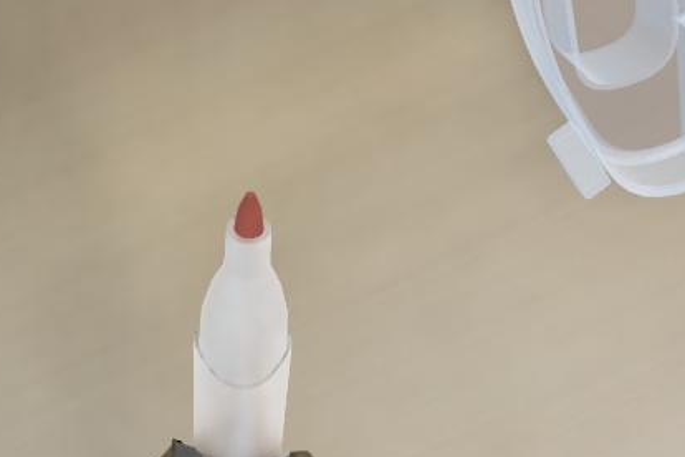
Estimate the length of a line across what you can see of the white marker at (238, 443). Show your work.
Physical span ≈ 1.2 cm
Edges: (194, 443), (281, 443)
Span in pixels = 281 − 194 = 87 px
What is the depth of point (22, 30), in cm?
15.7
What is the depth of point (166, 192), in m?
0.19
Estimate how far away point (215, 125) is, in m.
0.18
